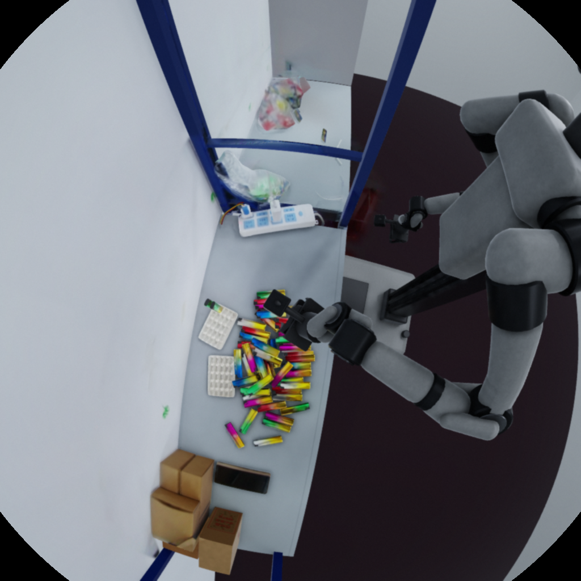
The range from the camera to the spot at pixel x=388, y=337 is 1.22 m.
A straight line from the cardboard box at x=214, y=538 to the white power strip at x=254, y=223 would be 0.92 m long.
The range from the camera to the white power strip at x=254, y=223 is 0.74 m.
